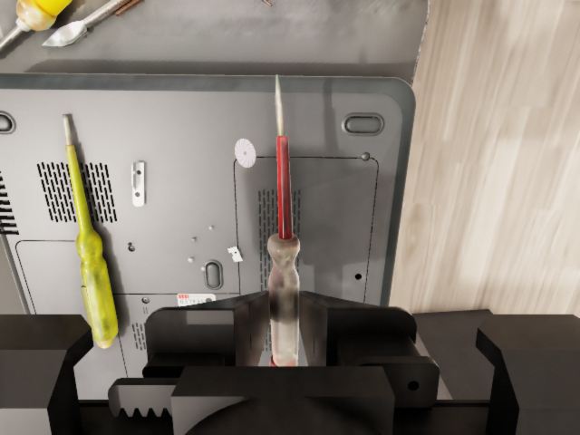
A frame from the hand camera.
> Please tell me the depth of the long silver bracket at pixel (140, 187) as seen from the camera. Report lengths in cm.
Around 18.9 centimetres.
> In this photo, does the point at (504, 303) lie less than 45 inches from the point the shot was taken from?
Yes.
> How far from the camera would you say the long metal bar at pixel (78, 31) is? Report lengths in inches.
It's roughly 7.6 inches from the lens.
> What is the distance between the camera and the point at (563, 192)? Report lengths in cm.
The point at (563, 192) sits about 50.9 centimetres away.
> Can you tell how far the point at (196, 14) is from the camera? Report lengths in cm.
I'd say 19.3 centimetres.
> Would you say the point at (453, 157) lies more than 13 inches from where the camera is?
Yes.
